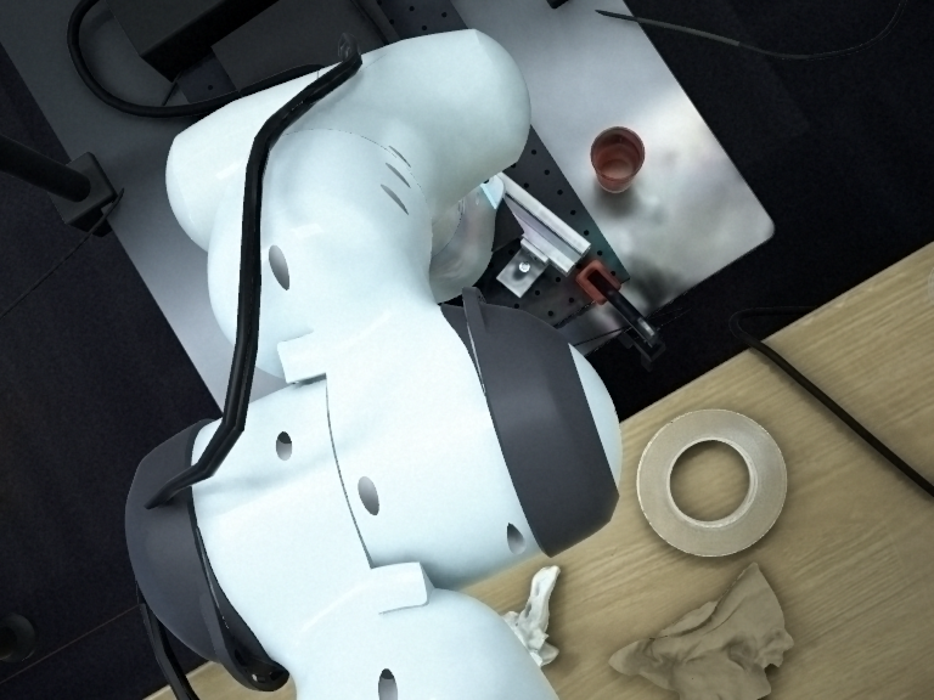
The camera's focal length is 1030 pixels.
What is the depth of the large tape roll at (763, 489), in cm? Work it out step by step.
Physical size ≈ 13.1 cm
Opposite edges: (637, 483), (786, 483)
Size in the image = 786 - 637 = 149 px
Depth = focal length * physical size / size in the image = 1030 * 13.1 / 149 = 90.6 cm
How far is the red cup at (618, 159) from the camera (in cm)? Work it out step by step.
Physical size ≈ 5.1 cm
Opposite edges: (591, 146), (638, 170)
Size in the image = sqrt((638 - 591)^2 + (170 - 146)^2) = 53 px
Depth = focal length * physical size / size in the image = 1030 * 5.1 / 53 = 99.1 cm
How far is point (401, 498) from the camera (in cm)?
40.3
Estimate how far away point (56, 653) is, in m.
1.88
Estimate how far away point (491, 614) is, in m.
0.40
